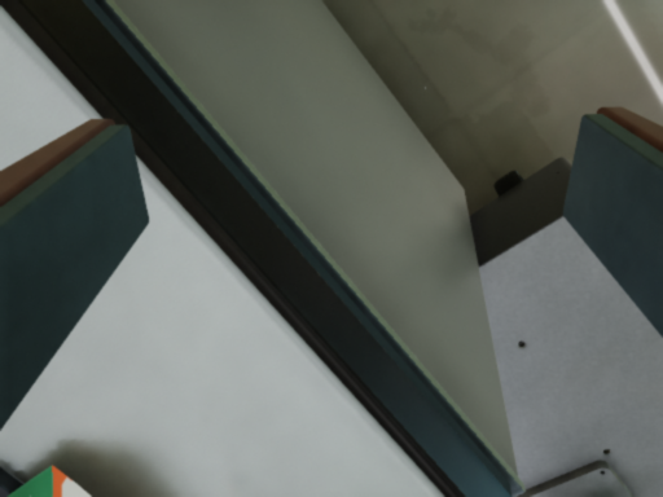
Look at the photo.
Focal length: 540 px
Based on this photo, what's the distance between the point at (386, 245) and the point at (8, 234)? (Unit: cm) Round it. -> About 36 centimeters
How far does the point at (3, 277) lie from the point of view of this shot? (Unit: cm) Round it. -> About 6 centimeters
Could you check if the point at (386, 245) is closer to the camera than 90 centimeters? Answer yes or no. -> Yes
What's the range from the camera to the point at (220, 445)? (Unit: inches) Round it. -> About 11 inches
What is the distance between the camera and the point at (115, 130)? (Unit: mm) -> About 91 millimeters
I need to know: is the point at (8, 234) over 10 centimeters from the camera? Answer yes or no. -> No
